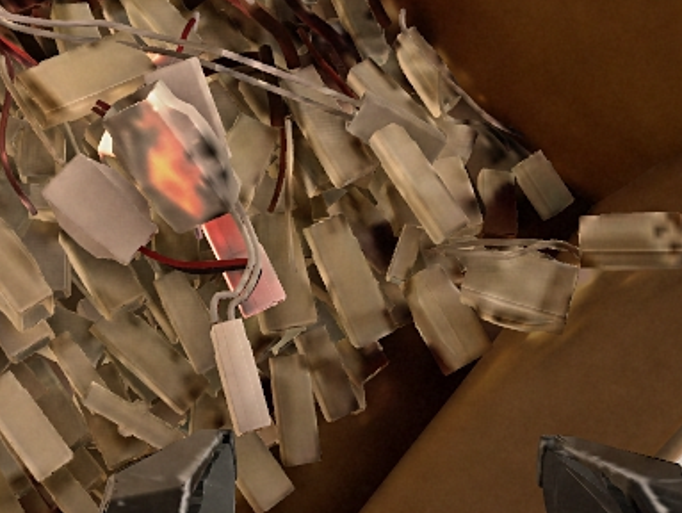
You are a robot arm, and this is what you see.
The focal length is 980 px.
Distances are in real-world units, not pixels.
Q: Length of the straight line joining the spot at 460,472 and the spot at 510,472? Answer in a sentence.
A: Measured in 3D, the distance from the spot at 460,472 to the spot at 510,472 is 1.3 inches.
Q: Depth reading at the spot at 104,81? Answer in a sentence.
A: The spot at 104,81 sits 8.8 inches from the camera.
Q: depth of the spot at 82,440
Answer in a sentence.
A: The camera sees the spot at 82,440 at a depth of 9.5 inches.
